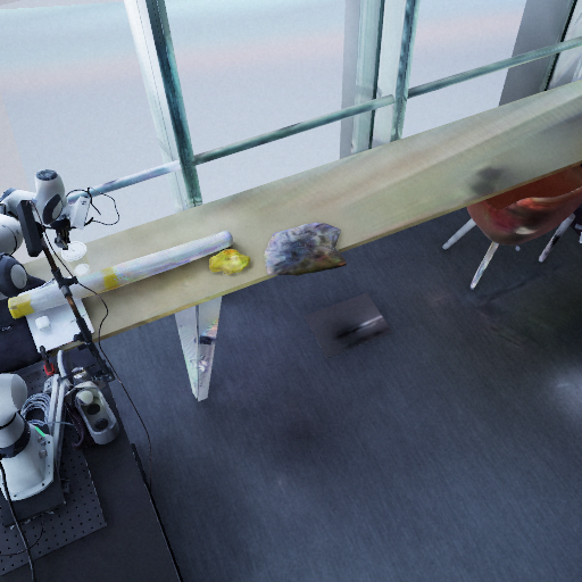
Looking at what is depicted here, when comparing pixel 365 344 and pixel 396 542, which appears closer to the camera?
pixel 396 542

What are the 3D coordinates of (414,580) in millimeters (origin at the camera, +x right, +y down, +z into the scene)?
(468, 1098, 2516)

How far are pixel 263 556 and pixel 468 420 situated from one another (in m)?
1.052

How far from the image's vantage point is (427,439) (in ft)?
9.354

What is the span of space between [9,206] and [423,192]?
5.218 ft

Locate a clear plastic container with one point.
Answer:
(82, 247)

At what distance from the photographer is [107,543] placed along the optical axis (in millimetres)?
1890

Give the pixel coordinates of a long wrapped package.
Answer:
(122,276)

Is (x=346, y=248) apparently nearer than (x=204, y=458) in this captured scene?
Yes

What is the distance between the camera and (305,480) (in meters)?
2.757

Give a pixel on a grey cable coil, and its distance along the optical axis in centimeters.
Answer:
[46, 418], 210.0 centimeters

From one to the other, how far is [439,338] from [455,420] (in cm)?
42.3

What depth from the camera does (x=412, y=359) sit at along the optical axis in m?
3.086

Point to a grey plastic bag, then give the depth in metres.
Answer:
[321,249], 2.560 metres

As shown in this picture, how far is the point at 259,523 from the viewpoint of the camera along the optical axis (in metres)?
2.656

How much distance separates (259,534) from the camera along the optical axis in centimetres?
262.9

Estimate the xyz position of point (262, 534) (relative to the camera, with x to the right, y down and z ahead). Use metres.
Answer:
(-0.115, 0.967, 2.629)

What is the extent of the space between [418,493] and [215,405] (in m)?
0.954

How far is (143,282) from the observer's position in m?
2.512

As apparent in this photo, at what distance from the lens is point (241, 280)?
250.7 cm

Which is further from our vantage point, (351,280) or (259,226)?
(351,280)
